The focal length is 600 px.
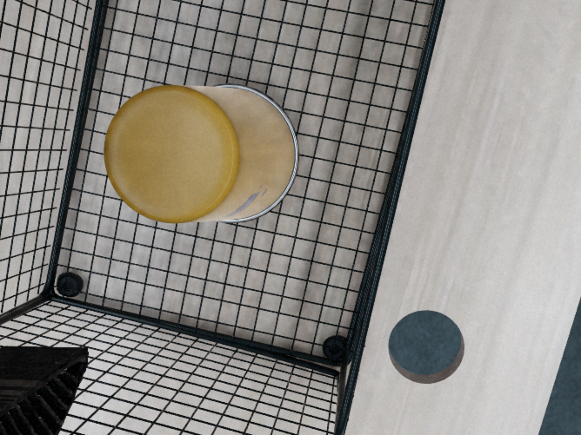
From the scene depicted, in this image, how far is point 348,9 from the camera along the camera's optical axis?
359 millimetres

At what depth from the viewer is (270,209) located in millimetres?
374

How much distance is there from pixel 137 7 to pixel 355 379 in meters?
0.258

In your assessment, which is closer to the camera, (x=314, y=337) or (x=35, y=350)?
(x=35, y=350)

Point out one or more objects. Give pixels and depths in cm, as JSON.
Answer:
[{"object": "black wire basket", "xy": [341, 355], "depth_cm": 38.5}, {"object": "yellow metal cup", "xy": [227, 162], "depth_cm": 26.4}]

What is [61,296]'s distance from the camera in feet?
1.337

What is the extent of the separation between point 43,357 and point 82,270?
0.803ft

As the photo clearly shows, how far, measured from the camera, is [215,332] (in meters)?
0.393

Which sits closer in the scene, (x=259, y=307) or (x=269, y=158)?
(x=269, y=158)

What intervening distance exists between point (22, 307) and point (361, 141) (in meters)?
0.226

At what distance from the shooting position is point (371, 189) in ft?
1.210

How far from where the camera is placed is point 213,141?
0.264m

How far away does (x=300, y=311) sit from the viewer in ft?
1.260

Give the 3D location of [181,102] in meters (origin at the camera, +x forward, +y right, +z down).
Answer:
(0.264, -0.047, -0.049)

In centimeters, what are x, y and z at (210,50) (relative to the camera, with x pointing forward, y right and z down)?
(37.5, -4.9, -10.3)

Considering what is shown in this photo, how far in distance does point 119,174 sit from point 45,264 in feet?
0.536

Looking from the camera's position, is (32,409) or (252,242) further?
(252,242)

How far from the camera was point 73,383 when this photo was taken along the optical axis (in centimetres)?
16.7
